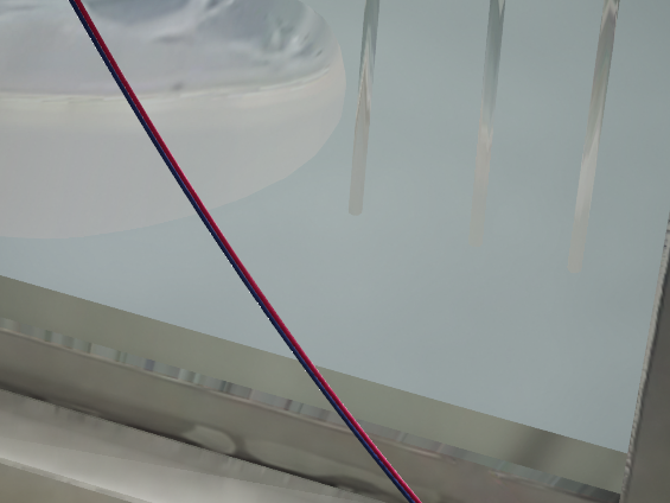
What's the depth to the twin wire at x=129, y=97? about 1.88 metres
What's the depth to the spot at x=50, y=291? about 2.30 metres
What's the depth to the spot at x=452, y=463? about 2.08 metres
